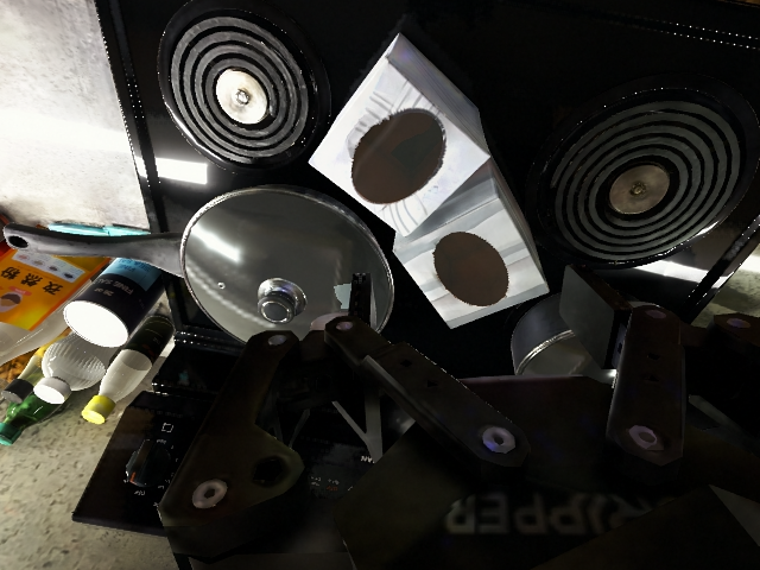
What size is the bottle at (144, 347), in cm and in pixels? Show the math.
Physical span ≈ 16.0 cm
Opposite edges: (108, 396), (166, 319)
Apparent span = √((166 − 108)² + (396 − 319)²) = 96 px
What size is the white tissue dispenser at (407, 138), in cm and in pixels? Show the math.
Physical span ≈ 11.5 cm
Opposite edges: (352, 96), (464, 182)
Apparent span = √((464 − 352)² + (182 − 96)²) = 141 px
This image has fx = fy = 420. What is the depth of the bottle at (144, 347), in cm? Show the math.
Distance = focal length × physical span / apparent span = 420 × 16.0 / 96 = 70.0 cm
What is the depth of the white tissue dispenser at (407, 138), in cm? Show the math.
Distance = focal length × physical span / apparent span = 420 × 11.5 / 141 = 34.3 cm
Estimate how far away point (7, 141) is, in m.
0.58
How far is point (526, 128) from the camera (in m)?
0.45
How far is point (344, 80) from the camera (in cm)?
43.7
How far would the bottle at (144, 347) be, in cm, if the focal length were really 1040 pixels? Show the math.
Distance = focal length × physical span / apparent span = 1040 × 16.0 / 96 = 173.3 cm
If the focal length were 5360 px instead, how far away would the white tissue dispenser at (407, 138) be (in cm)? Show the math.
Distance = focal length × physical span / apparent span = 5360 × 11.5 / 141 = 437.2 cm
